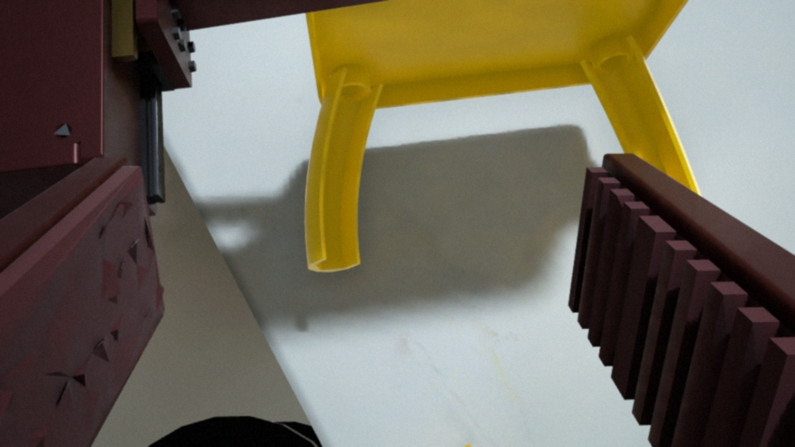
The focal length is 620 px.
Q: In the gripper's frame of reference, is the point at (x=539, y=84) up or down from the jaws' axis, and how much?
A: Down: 2.3 centimeters.
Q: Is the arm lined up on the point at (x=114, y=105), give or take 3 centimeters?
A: No.
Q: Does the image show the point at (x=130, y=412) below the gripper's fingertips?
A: Yes.
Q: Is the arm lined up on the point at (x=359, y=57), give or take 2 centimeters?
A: Yes.
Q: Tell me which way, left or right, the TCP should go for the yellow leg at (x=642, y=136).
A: Right.
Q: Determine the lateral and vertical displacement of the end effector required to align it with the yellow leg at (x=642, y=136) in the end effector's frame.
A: Right: 13.5 centimeters, down: 4.7 centimeters.
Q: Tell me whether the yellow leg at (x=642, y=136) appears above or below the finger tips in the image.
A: Above.
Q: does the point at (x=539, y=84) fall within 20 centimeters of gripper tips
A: No.
